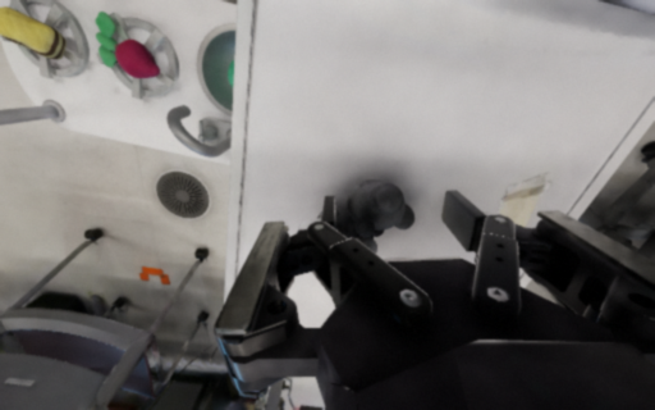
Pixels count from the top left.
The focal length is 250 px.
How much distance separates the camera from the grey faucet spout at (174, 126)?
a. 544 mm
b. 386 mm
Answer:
b.
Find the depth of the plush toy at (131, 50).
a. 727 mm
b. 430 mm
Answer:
b.
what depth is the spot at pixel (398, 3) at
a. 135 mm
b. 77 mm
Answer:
a.
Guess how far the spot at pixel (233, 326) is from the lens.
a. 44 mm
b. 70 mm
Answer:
b.
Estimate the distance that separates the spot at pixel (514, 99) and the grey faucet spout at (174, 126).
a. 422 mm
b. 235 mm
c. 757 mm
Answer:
a.
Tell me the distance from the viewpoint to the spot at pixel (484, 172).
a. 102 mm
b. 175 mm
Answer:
b.
